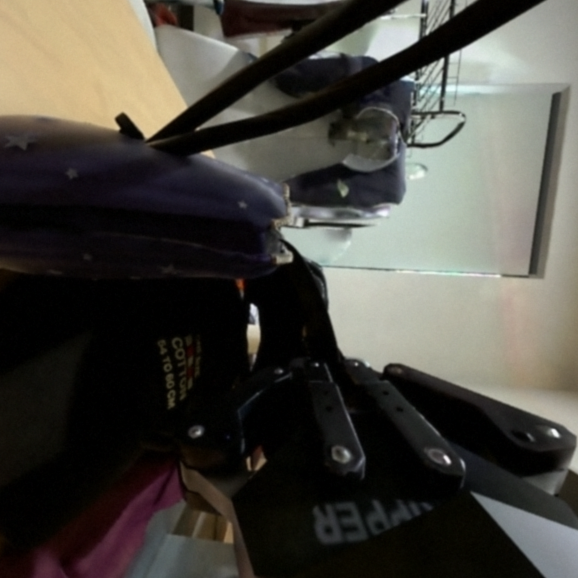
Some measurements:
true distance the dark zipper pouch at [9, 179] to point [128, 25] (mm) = 221
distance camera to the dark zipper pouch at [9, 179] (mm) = 54
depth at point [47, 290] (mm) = 111
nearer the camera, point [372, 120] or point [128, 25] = point [128, 25]
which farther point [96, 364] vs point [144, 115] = point [144, 115]
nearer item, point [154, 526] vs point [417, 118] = point [154, 526]
